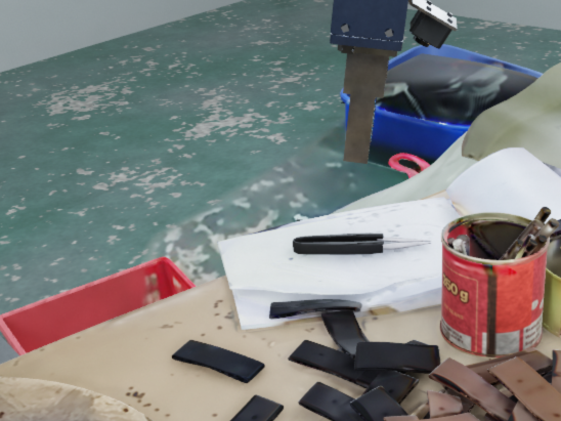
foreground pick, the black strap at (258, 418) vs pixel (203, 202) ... The black strap at (258, 418).
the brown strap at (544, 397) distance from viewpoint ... 18.8 inches.
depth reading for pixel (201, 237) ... 88.5 inches.
